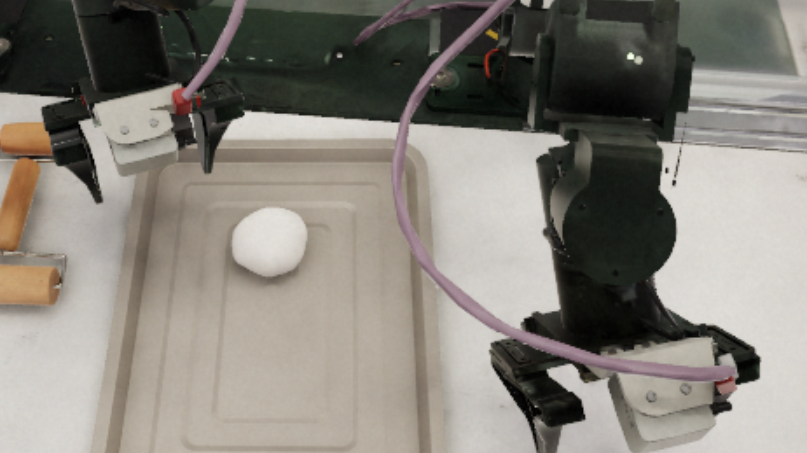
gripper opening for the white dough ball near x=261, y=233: 6.0 cm.
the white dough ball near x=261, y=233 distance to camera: 81.1 cm.
